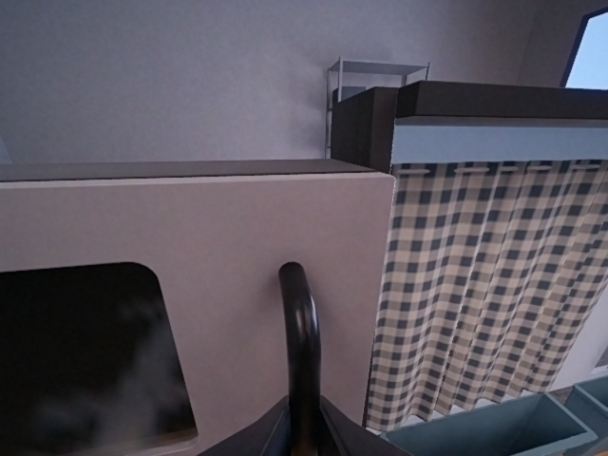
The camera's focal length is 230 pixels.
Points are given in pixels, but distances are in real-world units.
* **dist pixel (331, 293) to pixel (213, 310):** 1.8 inches.
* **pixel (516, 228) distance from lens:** 7.5 inches.
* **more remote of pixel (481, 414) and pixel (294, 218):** Pixel (481, 414).
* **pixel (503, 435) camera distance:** 13.5 inches.
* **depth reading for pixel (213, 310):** 3.4 inches.
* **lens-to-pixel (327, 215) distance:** 3.2 inches.
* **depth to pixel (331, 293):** 3.7 inches.
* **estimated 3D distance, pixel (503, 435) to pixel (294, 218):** 19.8 inches.
